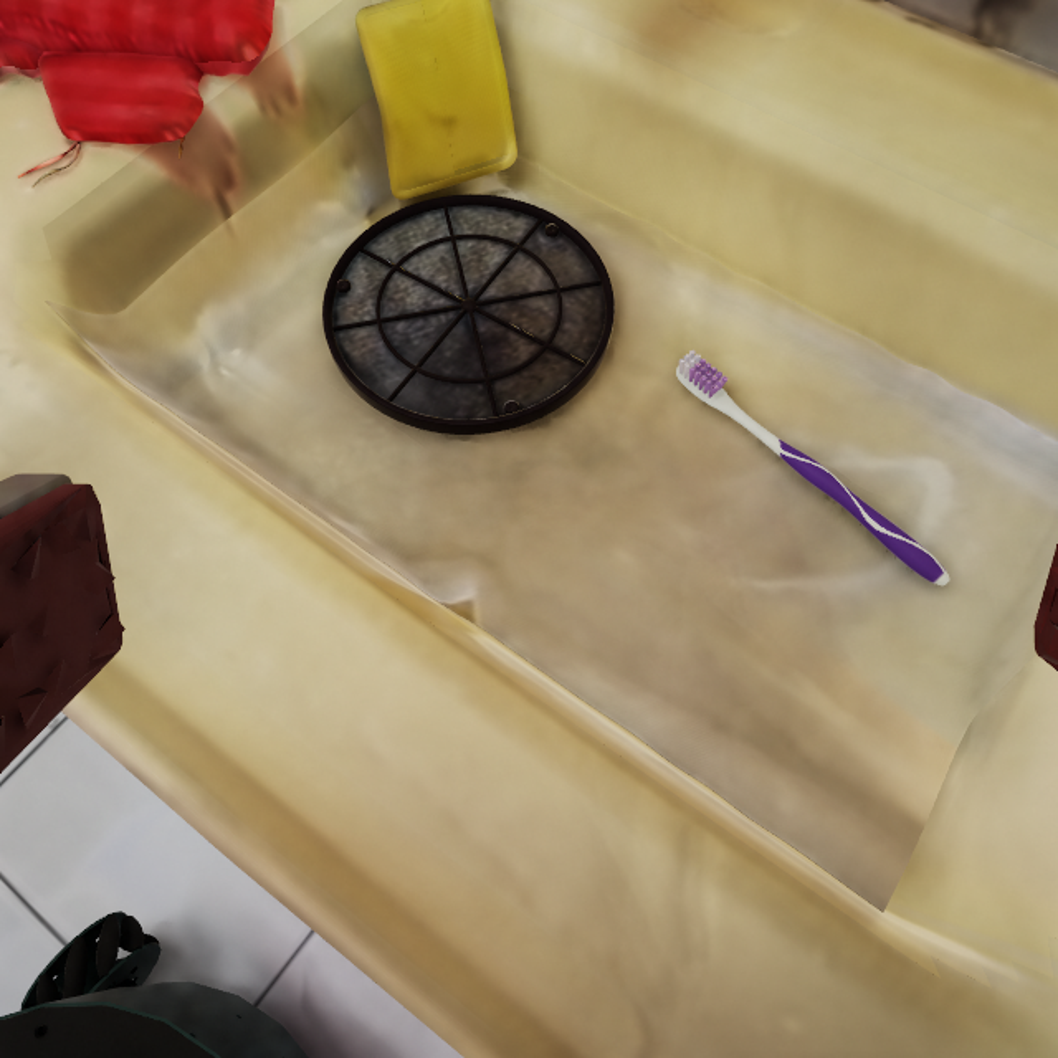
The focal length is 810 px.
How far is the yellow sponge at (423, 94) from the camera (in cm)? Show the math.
Real size ≈ 7.8 cm
Opposite edges: (378, 104), (505, 76)
Size in the image = √((505 − 378)² + (104 − 76)²) = 130 px
Distance = focal length × real size ÷ size in the image = 810 × 7.8 ÷ 130 = 48.6 cm
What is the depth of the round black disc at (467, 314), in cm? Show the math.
Real size ≈ 17.1 cm
Opposite edges: (322, 314), (614, 314)
Size in the image = 614 − 322 = 292 px
Distance = focal length × real size ÷ size in the image = 810 × 17.1 ÷ 292 = 47.4 cm
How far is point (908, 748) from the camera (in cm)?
35.5
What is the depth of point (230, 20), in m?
0.411
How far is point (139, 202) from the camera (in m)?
0.419
